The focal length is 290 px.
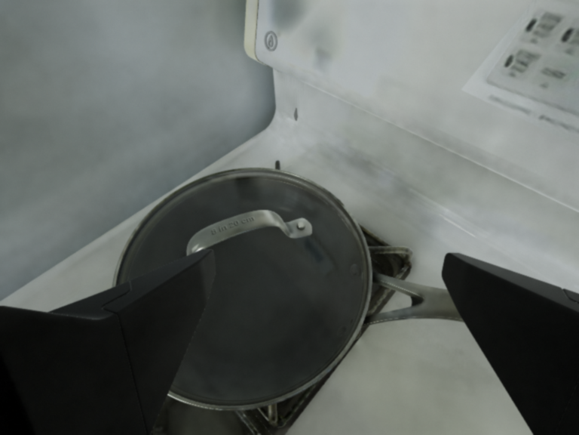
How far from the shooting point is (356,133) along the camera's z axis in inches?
14.63

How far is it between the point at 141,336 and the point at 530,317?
0.308 ft

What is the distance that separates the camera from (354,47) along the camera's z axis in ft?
0.861

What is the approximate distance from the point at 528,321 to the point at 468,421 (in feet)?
0.801

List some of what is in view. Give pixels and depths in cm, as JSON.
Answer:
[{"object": "stove grate", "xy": [372, 249], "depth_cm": 30.0}, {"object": "frying pan", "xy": [444, 309], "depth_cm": 19.9}]

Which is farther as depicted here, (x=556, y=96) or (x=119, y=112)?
(x=119, y=112)

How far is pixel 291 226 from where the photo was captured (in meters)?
0.233

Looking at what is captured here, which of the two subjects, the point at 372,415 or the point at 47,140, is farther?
the point at 47,140

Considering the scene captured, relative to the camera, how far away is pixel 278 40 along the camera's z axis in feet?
1.027

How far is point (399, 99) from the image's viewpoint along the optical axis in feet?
0.837

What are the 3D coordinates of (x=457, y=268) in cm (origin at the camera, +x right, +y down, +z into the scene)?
(5.7, 1.7, 9.8)

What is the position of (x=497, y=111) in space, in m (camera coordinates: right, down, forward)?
(0.153, -0.078, 0.213)

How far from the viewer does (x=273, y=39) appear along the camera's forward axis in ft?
1.041

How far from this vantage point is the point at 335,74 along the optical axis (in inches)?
11.24

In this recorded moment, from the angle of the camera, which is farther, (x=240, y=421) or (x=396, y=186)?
(x=396, y=186)

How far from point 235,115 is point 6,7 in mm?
261

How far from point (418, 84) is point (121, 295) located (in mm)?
261

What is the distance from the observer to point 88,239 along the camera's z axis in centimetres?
37.6
